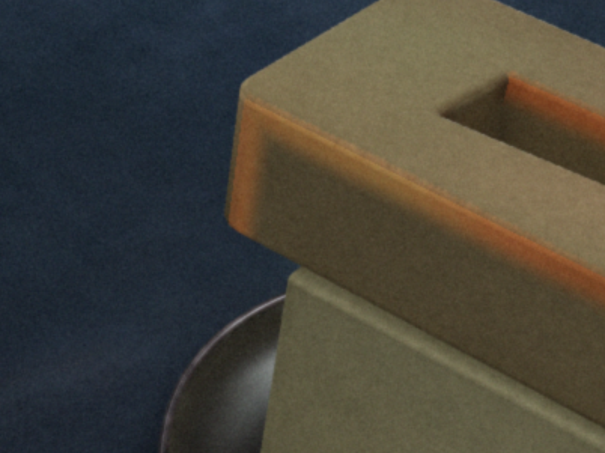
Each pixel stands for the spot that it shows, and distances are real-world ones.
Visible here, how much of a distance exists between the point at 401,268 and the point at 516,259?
2.4 cm

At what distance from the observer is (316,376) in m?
0.318

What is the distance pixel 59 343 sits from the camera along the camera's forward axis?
0.393 metres

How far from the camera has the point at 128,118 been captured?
0.471 meters

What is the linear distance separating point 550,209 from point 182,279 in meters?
0.151

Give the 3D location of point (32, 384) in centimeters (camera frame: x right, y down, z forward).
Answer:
(-6.0, 3.5, 38.1)

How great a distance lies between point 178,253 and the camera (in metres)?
0.426

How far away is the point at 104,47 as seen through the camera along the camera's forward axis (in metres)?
0.500

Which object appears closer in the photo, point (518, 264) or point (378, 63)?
point (518, 264)

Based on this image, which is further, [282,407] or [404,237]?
[282,407]

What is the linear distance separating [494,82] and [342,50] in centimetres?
2.9

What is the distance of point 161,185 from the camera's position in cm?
44.8

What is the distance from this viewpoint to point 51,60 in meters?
0.490

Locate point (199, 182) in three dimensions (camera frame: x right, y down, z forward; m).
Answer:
(-0.027, -0.011, 0.451)

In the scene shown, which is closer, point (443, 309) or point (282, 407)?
point (443, 309)

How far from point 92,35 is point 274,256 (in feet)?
0.367

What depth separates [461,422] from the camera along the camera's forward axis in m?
0.302

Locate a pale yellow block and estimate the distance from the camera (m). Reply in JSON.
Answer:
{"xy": [504, 119], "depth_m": 0.326}
